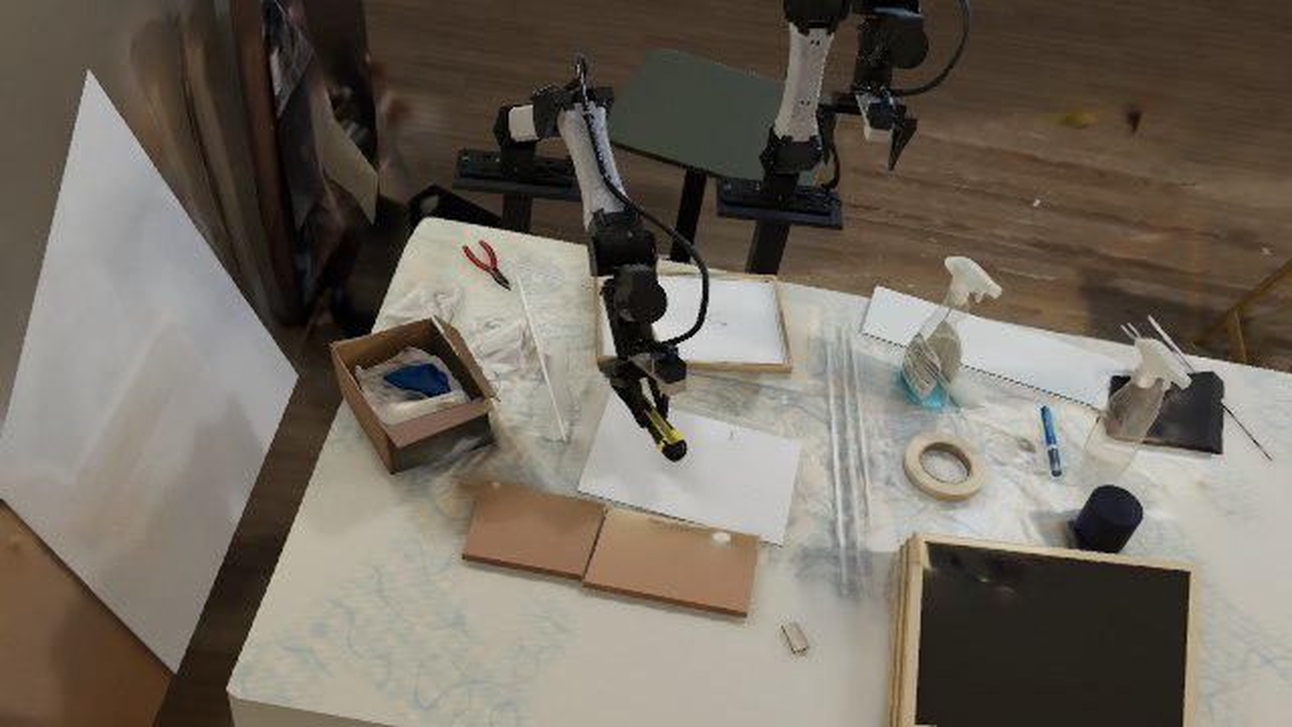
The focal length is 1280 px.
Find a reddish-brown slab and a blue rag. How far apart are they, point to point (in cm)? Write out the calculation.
Reddish-brown slab: at (661, 546), depth ~ 170.7 cm
Blue rag: at (416, 372), depth ~ 178.9 cm
Difference across the image ~ 41.2 cm
Depth difference = 178.9 - 170.7 = 8.2 cm
Total distance = sqrt(difference across the image**2 + depth difference**2) = sqrt(41.2**2 + 8.2**2) = 42.0 cm
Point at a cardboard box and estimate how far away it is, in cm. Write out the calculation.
Location: (402, 447)
Edge pixels: (399, 325), (439, 460)
Apparent size = sqrt((439 - 399)**2 + (460 - 325)**2) = 141 px
Real size ~ 20.2 cm
Distance from the camera = focal length * real size / apparent size = 1280 * 20.2 / 141 = 183.4 cm
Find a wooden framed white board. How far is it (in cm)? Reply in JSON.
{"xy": [786, 366], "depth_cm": 197.3}
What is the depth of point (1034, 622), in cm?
165.4
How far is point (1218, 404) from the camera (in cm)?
205.6
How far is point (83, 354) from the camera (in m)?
2.084
